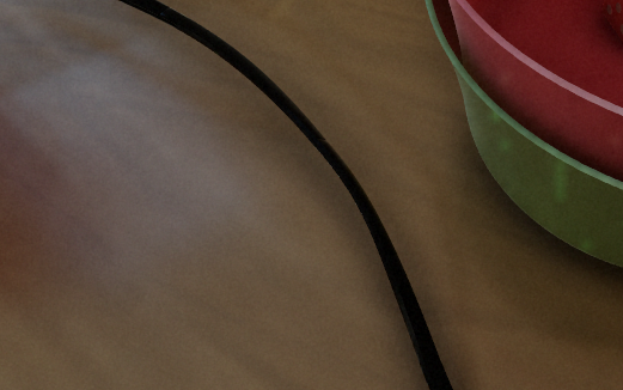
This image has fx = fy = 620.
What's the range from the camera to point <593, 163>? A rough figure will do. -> around 10 centimeters
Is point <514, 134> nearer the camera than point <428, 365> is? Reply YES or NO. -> YES
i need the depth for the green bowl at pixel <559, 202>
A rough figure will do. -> around 11 centimeters
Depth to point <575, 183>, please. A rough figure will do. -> around 10 centimeters
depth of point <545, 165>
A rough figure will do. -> around 10 centimeters
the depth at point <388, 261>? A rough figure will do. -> around 13 centimeters
